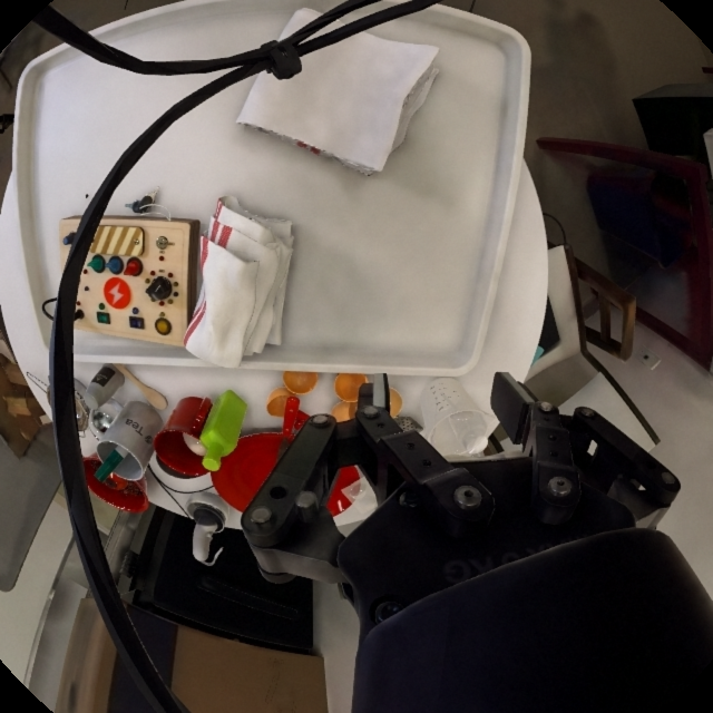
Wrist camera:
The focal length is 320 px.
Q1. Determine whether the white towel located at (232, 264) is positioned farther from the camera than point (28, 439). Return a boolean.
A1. False

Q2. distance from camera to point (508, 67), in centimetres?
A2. 23.3

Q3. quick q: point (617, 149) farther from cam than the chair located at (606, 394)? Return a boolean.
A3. False

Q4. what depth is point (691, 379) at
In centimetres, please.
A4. 67.3

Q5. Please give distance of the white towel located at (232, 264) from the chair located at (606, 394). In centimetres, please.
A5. 103.9

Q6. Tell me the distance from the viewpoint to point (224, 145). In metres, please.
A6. 0.271

